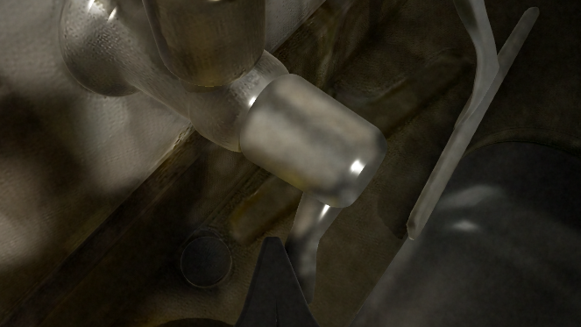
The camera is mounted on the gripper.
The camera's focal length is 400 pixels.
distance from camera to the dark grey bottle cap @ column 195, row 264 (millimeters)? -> It's about 234 mm away.
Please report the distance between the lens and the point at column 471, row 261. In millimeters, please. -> It's about 393 mm away.
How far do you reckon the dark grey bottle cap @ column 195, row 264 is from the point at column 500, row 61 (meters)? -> roughly 0.251 m
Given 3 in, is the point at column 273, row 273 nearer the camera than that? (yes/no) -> No.
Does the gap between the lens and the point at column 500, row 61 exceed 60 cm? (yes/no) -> No.
